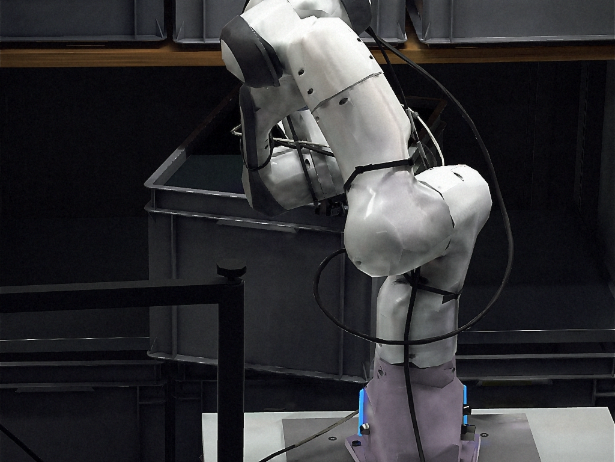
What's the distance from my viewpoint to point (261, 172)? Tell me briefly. 358 centimetres.
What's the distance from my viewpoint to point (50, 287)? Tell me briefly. 262 centimetres.
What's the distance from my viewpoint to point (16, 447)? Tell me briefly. 429 centimetres.
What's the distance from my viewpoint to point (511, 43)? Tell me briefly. 406 centimetres.
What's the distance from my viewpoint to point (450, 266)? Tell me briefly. 321 centimetres.
